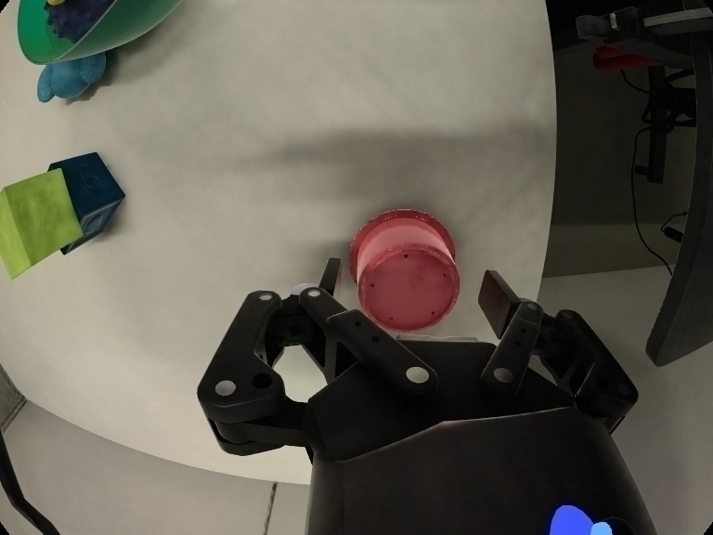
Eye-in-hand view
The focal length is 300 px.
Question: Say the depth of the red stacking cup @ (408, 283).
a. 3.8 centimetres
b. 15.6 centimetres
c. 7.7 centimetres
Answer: b

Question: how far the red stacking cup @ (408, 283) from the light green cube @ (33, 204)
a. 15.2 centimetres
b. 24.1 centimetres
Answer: b

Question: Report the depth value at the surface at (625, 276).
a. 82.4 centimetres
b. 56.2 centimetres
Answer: a

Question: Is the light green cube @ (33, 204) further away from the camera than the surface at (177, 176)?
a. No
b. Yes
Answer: a

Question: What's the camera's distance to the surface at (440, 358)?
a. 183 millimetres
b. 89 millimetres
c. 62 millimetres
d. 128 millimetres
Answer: b

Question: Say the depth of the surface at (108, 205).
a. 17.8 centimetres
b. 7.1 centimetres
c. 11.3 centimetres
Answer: a

